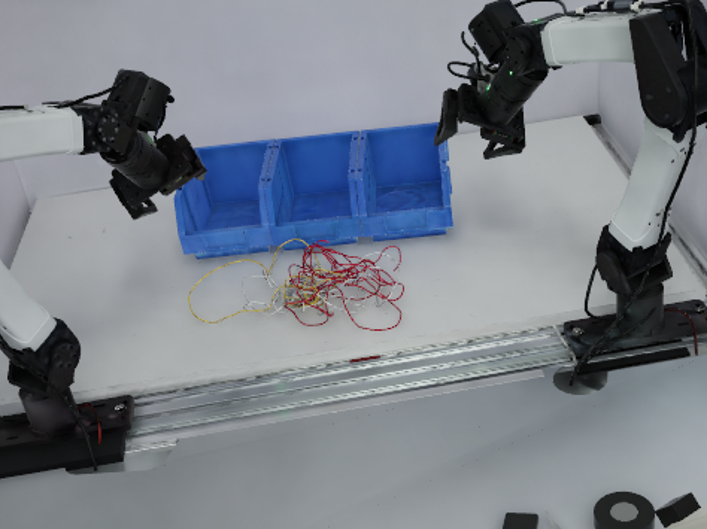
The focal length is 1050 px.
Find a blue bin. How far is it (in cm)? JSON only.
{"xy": [418, 194], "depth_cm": 190.5}
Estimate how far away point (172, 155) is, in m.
1.48
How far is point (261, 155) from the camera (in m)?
1.91
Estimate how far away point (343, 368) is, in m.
1.46
